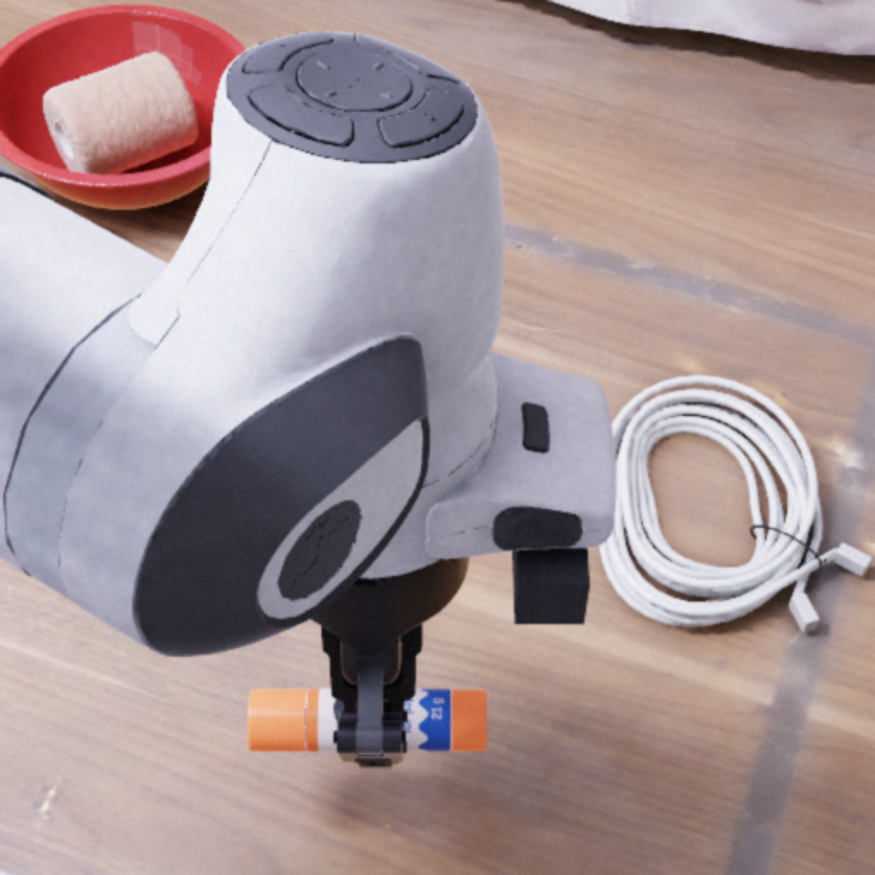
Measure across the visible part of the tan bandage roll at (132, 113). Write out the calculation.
Real span: about 8.7 cm
Opposite edges: (55, 141), (188, 93)
Apparent span = sqrt((188 - 55)^2 + (141 - 93)^2) = 141 px
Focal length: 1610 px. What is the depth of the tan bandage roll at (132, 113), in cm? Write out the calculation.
Depth = focal length * real span / apparent span = 1610 * 8.7 / 141 = 99.3 cm
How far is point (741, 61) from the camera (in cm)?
110.3
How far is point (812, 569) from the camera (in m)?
0.839
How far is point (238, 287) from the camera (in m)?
0.416
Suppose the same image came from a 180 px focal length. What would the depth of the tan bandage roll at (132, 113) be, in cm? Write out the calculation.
Depth = focal length * real span / apparent span = 180 * 8.7 / 141 = 11.1 cm
